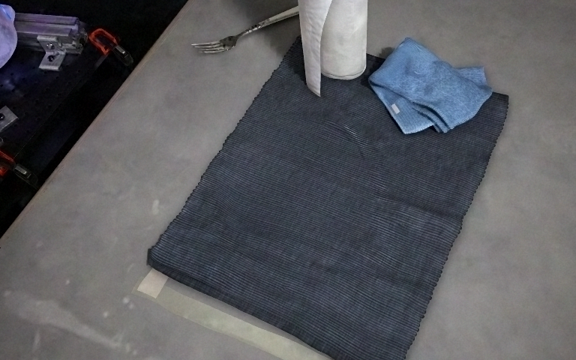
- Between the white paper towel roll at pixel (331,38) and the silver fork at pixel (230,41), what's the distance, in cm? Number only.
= 20.1
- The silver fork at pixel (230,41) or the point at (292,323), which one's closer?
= point at (292,323)
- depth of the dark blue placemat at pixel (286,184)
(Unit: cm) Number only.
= 76.1
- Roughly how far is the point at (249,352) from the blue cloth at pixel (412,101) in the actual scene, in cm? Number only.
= 38.9
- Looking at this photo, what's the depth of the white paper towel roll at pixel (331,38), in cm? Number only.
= 76.2
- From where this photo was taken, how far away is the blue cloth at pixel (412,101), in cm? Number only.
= 77.9
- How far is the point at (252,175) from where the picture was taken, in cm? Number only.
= 77.3
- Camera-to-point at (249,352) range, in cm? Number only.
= 66.1
